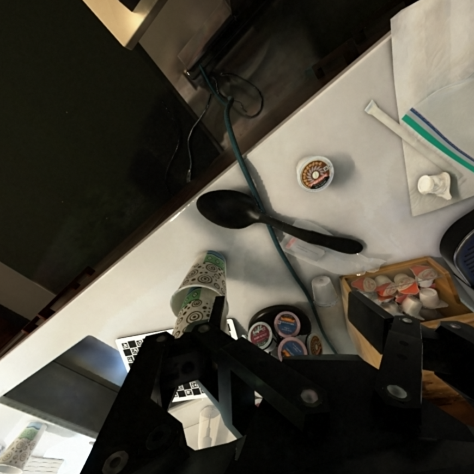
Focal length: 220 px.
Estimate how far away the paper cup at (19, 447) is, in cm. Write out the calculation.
Actual span ~ 7.6 cm
Opposite edges: (12, 441), (30, 456)
Span in pixels = sqrt((30 - 12)**2 + (456 - 441)**2) = 23 px
Distance from the camera = focal length * actual span / span in pixels = 220 * 7.6 / 23 = 72.7 cm
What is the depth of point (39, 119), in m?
1.07
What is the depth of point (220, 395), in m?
0.09
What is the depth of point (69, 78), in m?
0.99
